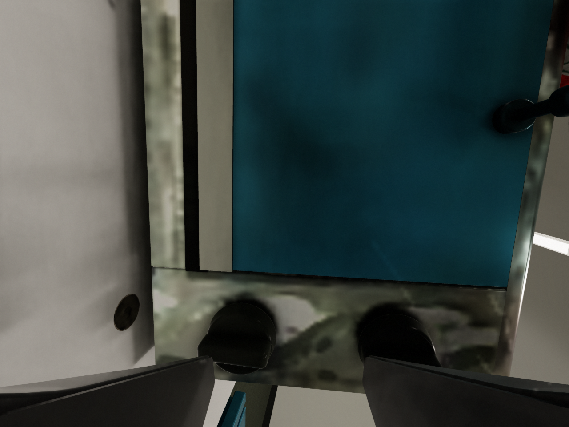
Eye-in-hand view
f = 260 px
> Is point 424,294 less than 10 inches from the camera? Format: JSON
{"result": true}
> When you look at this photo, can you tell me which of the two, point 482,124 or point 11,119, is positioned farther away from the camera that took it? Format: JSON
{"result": "point 482,124"}
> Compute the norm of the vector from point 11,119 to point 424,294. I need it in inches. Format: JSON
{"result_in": 7.3}
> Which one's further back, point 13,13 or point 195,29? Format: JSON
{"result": "point 195,29"}
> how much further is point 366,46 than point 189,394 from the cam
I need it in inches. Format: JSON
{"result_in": 2.0}
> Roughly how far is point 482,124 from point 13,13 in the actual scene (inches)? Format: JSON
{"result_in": 7.3}
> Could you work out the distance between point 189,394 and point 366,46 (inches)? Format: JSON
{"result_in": 5.8}
